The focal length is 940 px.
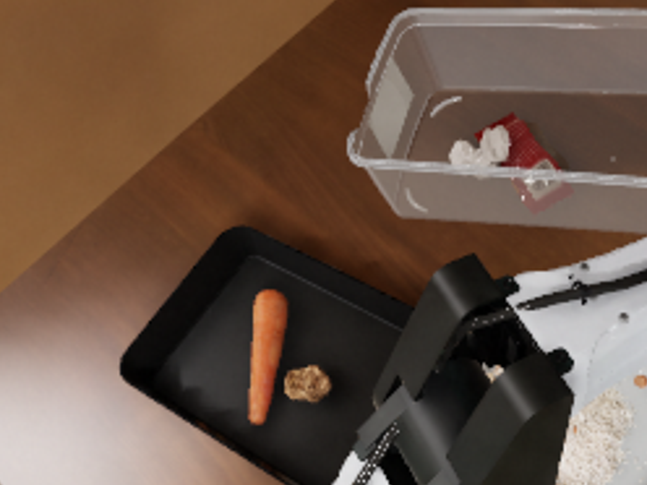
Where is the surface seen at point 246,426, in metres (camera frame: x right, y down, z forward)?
(-0.068, 0.165, 0.845)

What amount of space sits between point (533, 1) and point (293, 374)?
488mm

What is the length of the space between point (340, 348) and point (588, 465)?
0.840 feet

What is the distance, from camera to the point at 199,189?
1.03 metres

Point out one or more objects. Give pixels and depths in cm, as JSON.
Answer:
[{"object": "clear plastic bin", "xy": [556, 61], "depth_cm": 90.5}, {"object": "long orange scrap", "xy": [270, 337], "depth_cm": 85.9}]

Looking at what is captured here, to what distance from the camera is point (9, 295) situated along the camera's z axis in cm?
103.4

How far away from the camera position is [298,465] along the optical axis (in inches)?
31.72

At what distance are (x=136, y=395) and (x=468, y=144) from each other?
394 millimetres

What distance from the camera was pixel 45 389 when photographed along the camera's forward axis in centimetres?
95.0

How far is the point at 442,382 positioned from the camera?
1.557 ft

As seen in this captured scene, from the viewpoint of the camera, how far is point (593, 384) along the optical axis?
0.43 metres

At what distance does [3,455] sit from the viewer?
923 millimetres

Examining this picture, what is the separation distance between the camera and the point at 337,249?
3.033 ft

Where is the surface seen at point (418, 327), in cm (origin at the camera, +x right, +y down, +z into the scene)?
(4.7, 4.2, 46.3)
